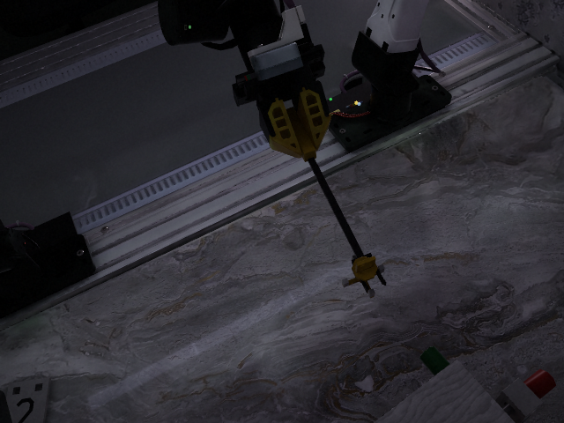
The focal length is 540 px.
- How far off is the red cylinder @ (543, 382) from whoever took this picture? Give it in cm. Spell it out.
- forty-seven centimetres
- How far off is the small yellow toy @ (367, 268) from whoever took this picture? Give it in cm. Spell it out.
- forty-nine centimetres
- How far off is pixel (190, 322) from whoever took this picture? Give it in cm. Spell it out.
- seventy centimetres
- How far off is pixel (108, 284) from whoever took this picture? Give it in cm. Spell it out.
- seventy-five centimetres
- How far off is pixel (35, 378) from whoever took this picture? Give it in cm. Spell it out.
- sixty-eight centimetres
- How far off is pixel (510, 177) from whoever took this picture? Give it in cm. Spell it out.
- seventy-eight centimetres
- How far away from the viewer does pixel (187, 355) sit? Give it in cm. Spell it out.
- sixty-seven centimetres
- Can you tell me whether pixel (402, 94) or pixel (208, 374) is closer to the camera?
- pixel (208, 374)
